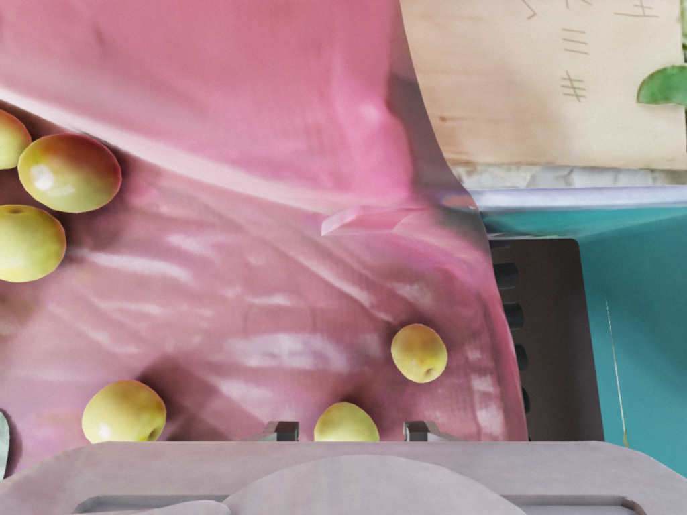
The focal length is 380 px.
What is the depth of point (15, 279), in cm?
18.5
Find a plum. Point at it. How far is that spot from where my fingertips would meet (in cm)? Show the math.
Where the fingertips would meet: at (351, 436), depth ≈ 18.6 cm
Plum: at (47, 173), depth ≈ 17.1 cm
Forward = object depth - fingertip depth = 17.1 - 18.6 = -1.5 cm
Right of the fingertips ≈ -13.8 cm
Down from the fingertips ≈ -12.7 cm
Straight-line distance = sqrt(forward^2 + right^2 + down^2) = sqrt((-1.5)^2 + (-13.8)^2 + (-12.7)^2) = 18.8 cm
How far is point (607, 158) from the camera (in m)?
0.235
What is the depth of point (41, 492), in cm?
9.8
